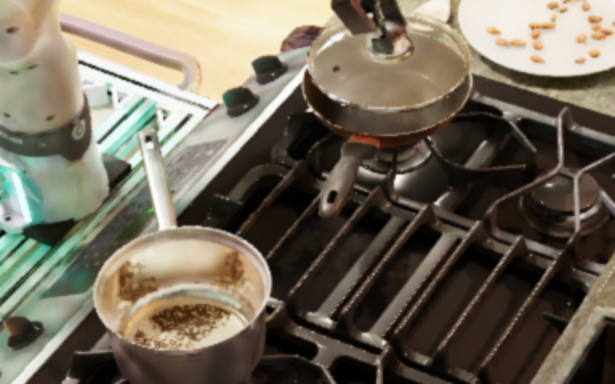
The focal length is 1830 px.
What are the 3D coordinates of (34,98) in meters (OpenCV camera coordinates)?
(-0.325, -0.112, 2.185)

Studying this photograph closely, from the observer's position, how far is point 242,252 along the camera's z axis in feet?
6.239

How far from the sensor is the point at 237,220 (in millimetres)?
2140

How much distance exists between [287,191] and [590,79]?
0.430 meters

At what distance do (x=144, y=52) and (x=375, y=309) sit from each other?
71.7 cm

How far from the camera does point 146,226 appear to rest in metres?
2.151

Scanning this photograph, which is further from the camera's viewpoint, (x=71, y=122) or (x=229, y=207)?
(x=71, y=122)

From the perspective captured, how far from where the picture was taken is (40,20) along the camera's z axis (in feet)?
6.748

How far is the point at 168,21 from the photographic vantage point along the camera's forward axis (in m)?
4.005

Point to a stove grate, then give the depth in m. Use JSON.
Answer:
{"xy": [415, 288], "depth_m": 2.005}

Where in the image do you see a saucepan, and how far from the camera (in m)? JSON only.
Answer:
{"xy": [192, 340], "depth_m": 1.913}

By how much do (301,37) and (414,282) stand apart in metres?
0.516

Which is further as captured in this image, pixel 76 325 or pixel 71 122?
pixel 71 122

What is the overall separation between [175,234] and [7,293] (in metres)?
0.391

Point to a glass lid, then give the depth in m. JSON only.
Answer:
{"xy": [333, 55], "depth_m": 2.140}

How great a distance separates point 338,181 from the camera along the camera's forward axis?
200.9cm

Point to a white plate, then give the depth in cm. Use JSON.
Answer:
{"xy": [513, 15], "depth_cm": 241.0}

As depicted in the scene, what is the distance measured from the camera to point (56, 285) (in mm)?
2135

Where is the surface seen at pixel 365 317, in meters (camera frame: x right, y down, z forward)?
(0.064, 0.138, 2.010)

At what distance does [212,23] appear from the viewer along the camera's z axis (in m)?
3.994
